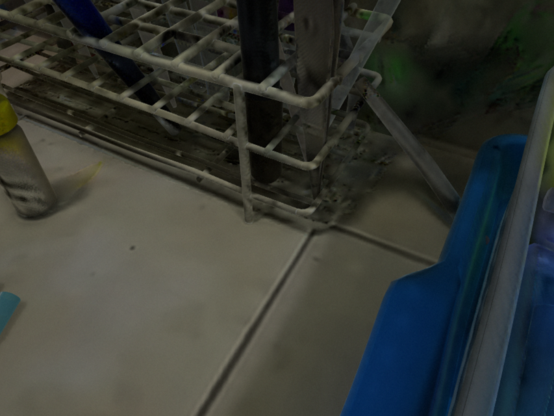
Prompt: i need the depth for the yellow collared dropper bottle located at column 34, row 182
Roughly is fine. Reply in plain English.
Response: 21 cm from the camera.

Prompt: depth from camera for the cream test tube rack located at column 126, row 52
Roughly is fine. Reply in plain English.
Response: It's 19 cm away.

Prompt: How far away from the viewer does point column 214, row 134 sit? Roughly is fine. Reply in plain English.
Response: Estimated at 19 cm.

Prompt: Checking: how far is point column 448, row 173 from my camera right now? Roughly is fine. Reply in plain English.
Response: Its depth is about 25 cm.

